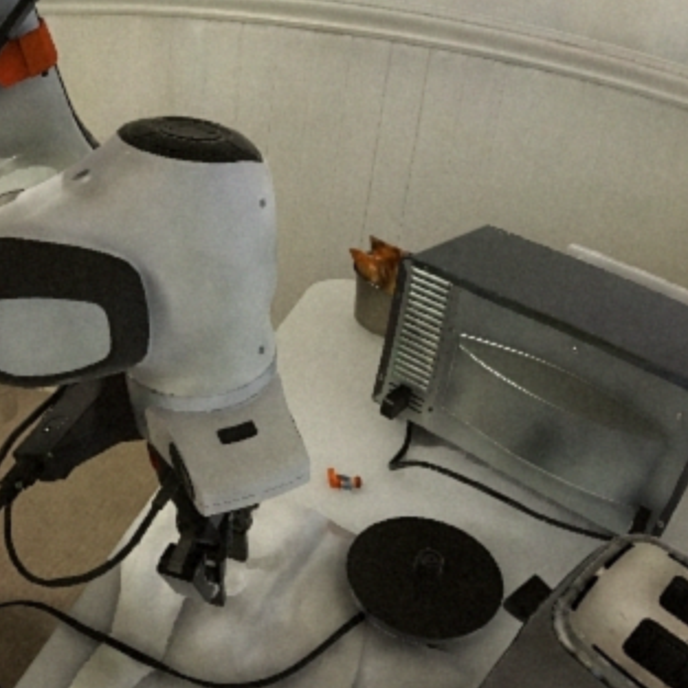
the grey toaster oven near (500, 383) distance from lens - 25.1 inches.
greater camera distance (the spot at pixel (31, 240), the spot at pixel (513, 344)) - The spot at pixel (513, 344).
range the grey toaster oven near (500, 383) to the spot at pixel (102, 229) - 17.7 inches.
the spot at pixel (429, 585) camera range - 21.2 inches.
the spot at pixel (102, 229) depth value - 11.1 inches.
